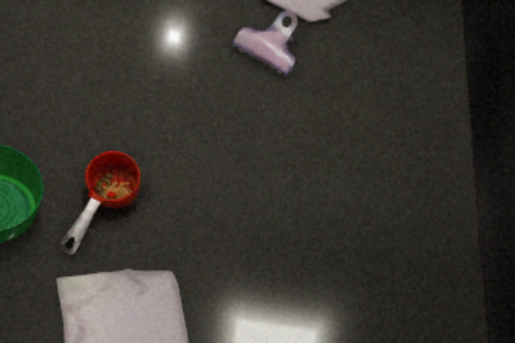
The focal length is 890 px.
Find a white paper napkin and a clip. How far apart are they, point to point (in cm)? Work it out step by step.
White paper napkin: pixel (109, 330), depth: about 97.9 cm
Clip: pixel (281, 62), depth: about 123.4 cm
Offset across the image: about 39.6 cm
Depth offset = 123.4 - 97.9 = 25.5 cm
Straight-line distance = sqrt(offset across the image^2 + depth offset^2) = sqrt(39.6^2 + 25.5^2) = 47.1 cm
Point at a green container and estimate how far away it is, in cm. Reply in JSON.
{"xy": [12, 185], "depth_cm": 103.6}
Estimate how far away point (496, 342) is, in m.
2.23
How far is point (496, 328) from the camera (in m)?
2.26
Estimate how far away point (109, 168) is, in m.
1.07
